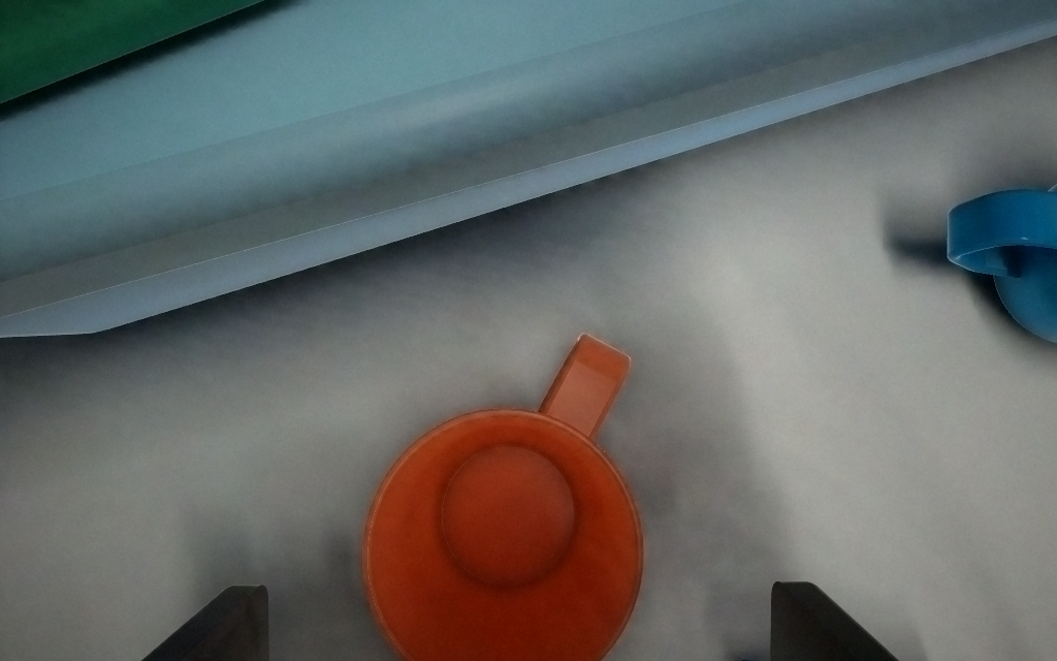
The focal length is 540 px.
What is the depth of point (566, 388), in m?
0.114
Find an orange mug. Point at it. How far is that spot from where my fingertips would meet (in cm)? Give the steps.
Where the fingertips would meet: at (522, 602), depth ≈ 10.4 cm
Orange mug: at (500, 564), depth ≈ 13.9 cm
Ahead = object depth - fingertip depth = 13.9 - 10.4 = 3.5 cm
Right of the fingertips ≈ -0.6 cm
Down from the fingertips ≈ 0.8 cm
Total distance = √(ahead² + right² + down²) = √(3.5² + (-0.6)² + 0.8²) = 3.6 cm
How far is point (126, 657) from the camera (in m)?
0.139
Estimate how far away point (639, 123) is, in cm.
6.3
